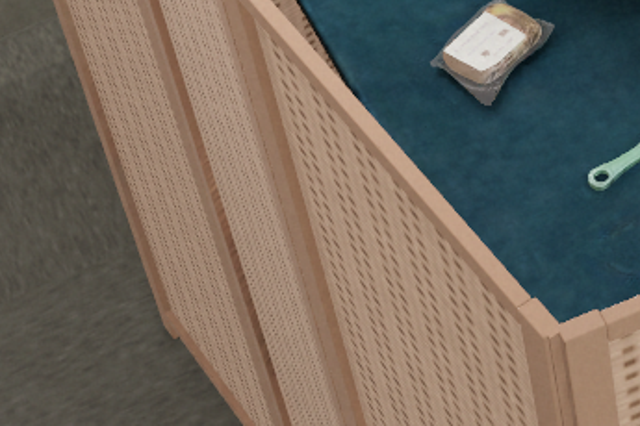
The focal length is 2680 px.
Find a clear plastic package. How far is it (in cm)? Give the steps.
Pixel: (470, 62)
Edge pixels: (460, 83), (522, 11)
Span in the image = √((522 − 460)² + (83 − 11)²) = 95 px
True span ≈ 12.5 cm
Distance from the camera = focal length × true span ÷ span in the image = 2680 × 12.5 ÷ 95 = 352.6 cm
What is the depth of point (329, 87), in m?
2.100
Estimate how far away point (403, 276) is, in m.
2.247
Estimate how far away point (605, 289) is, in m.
3.129
